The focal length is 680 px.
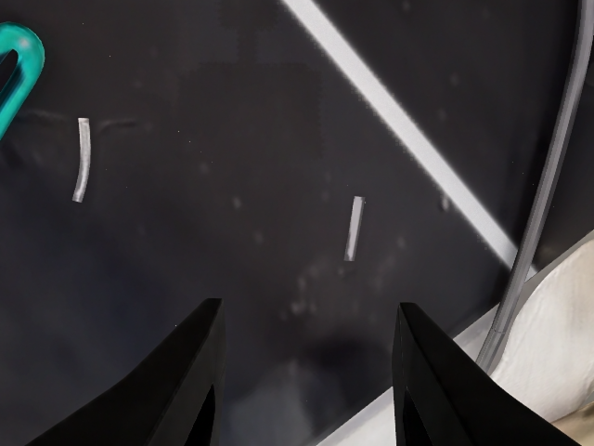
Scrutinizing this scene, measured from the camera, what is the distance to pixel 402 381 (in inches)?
4.25

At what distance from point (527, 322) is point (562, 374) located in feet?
0.113

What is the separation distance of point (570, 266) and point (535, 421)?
0.733 ft

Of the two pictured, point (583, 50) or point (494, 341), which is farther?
point (494, 341)

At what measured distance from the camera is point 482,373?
85 millimetres

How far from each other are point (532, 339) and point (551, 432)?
0.756 ft

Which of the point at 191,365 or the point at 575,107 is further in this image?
the point at 575,107

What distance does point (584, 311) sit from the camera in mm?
288

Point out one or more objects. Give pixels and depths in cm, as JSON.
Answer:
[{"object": "dark grey cable", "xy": [569, 99], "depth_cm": 25.0}]

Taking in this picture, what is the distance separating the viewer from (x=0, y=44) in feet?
0.748

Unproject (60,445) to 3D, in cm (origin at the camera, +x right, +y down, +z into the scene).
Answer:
(-2.3, 2.2, 6.6)

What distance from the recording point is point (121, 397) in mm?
77

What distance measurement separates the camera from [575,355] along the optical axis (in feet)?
0.960

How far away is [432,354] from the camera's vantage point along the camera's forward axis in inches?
3.57

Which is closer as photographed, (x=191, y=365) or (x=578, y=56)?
(x=191, y=365)

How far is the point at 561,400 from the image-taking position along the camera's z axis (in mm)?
307

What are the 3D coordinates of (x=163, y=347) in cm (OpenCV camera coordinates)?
(-1.8, 1.7, 9.1)

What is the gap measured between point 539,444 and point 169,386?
0.041 m
